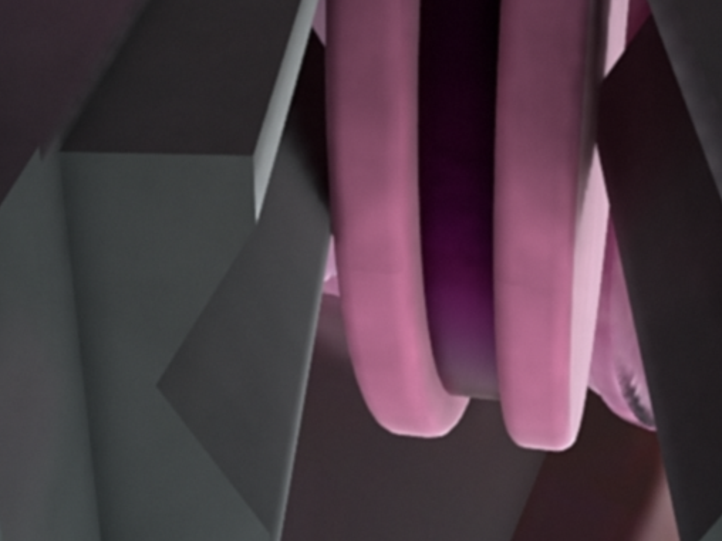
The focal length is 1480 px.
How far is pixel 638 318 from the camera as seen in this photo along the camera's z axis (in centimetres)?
8.5

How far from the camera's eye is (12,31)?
67 millimetres

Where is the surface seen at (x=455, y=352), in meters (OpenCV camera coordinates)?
(0.007, 0.006, 0.109)

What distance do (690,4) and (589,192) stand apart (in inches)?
1.36

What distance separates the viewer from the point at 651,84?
10.2 cm

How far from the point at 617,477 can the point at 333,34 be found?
0.342 m

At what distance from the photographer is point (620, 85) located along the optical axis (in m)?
0.108

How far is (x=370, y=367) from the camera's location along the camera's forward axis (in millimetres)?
105

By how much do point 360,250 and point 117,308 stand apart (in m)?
0.036

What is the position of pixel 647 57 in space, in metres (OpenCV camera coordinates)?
(0.021, -0.015, 0.106)

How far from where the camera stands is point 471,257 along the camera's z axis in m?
0.099

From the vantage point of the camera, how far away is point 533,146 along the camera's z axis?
0.088 metres

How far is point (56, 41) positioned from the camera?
6.6 cm

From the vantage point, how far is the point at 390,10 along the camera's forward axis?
0.087 meters

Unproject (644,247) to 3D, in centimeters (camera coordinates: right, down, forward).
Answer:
(1.7, -0.1, 8.8)
